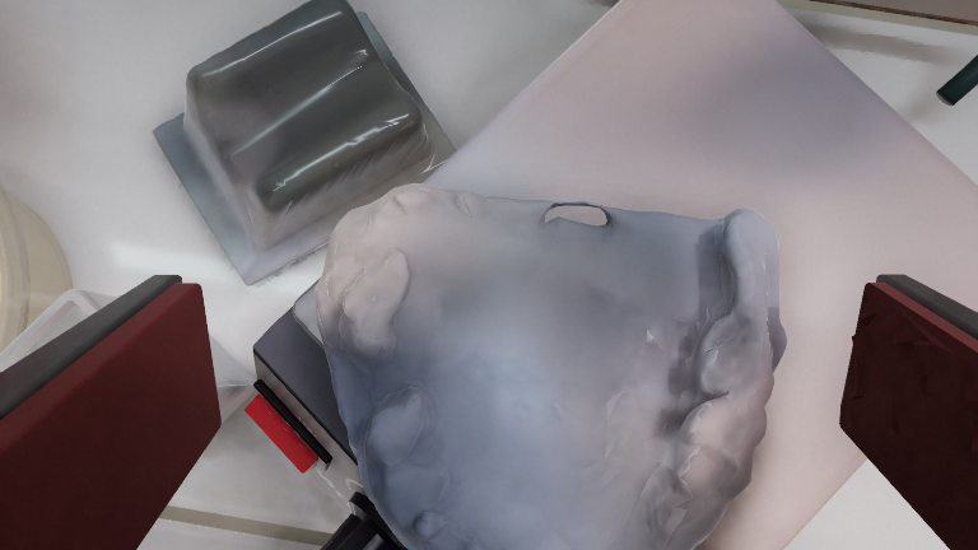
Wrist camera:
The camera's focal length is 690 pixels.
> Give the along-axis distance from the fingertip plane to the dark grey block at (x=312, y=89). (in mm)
110mm.
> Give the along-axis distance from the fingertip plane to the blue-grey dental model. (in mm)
16mm.
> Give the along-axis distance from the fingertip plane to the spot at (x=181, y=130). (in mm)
123mm.
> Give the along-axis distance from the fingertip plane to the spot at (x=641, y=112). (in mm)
44mm.
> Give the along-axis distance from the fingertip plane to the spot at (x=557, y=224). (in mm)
24mm.
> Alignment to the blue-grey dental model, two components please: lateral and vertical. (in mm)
11mm to the right, 10mm down.
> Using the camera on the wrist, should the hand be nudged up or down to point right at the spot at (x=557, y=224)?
Up.
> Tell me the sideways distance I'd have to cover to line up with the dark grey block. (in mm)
53mm to the left.
